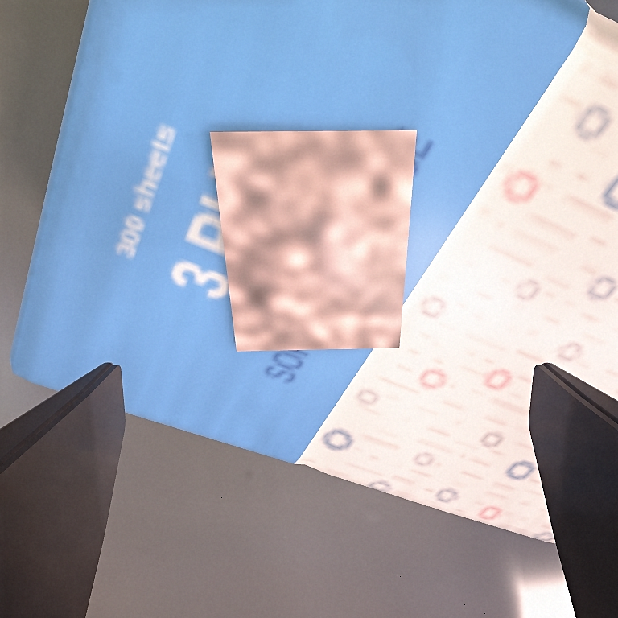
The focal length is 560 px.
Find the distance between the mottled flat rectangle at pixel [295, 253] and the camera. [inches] Maybe 5.5 inches.
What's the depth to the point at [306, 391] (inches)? Around 6.7 inches.
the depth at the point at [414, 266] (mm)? Somewhere near 146 millimeters.
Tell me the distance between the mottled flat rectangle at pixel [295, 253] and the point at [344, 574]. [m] 0.301 meters
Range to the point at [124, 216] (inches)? Estimated at 5.4 inches.
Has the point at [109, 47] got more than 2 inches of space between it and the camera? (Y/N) Y
